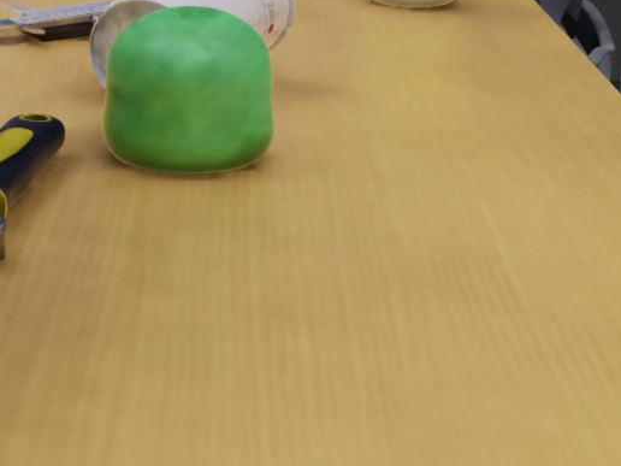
Prompt: What distance separates the green apple seen at <210, 80> from the silver caliper seen at <81, 16>? [metres]
Response: 0.290 meters.

Prompt: Before I do anything, I need to know how wide the green apple is. [metres]
Response: 0.076 meters.

Prompt: Can you tell how far the silver caliper is from the camera? [metres]
Response: 1.023 meters.

